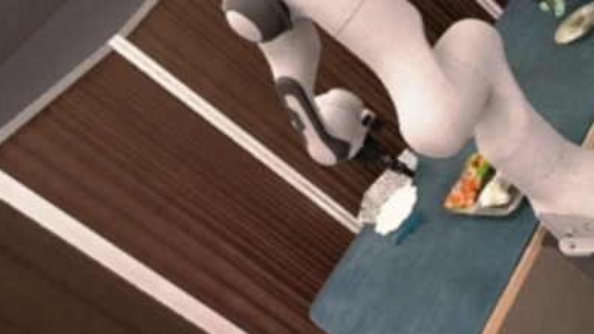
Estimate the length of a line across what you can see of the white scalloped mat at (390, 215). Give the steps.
Physical size ≈ 17.0 cm
Edges: (376, 232), (414, 188)
Size in the image = √((414 − 376)² + (232 − 188)²) = 58 px
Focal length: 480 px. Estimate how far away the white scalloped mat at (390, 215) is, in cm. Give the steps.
Depth = focal length × physical size ÷ size in the image = 480 × 17.0 ÷ 58 = 140.7 cm
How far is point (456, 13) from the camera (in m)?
2.179
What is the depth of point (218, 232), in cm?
161.7
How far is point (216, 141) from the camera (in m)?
1.770
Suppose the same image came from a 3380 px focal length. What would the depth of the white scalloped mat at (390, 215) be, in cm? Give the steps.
Depth = focal length × physical size ÷ size in the image = 3380 × 17.0 ÷ 58 = 990.7 cm
